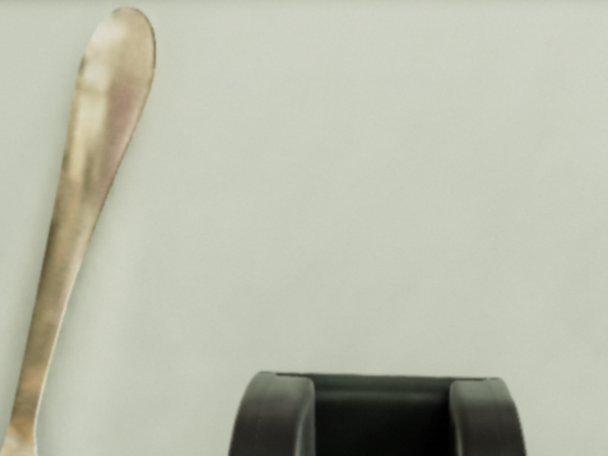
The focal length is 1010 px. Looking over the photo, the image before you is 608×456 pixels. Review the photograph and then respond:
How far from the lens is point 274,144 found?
23.8cm

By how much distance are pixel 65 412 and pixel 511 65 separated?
0.132 m

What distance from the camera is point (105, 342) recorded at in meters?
0.242

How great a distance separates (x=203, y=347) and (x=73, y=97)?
6.4 centimetres

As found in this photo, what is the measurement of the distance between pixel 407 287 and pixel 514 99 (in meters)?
0.050

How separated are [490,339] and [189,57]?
0.311 feet

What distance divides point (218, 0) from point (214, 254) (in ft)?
0.189

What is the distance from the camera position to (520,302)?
232 millimetres

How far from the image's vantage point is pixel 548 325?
231 mm

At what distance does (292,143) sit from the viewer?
9.34 inches

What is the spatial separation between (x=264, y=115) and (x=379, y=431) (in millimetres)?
89

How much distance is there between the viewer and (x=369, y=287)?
236mm

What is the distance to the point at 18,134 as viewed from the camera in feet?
0.799

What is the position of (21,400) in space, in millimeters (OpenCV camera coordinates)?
(-63, 39, 233)

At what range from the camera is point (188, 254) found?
0.786 feet

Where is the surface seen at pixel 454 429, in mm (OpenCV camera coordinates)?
(24, 32, 159)

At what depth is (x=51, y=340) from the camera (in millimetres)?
233

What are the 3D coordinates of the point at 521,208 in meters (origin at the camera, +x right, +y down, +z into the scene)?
(0.050, -0.005, 0.232)
